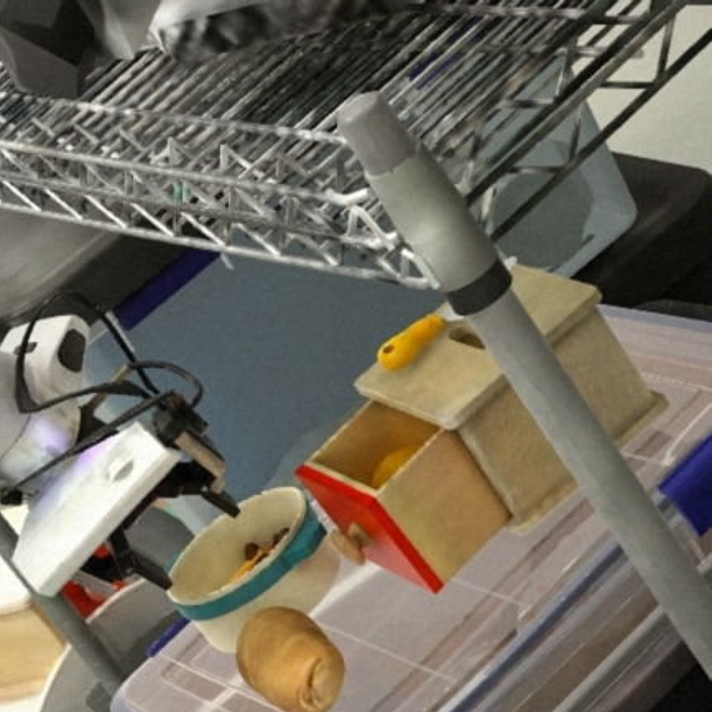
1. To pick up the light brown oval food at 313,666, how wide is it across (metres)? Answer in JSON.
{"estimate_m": 0.06}
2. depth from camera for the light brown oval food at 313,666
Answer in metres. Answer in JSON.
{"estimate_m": 2.02}
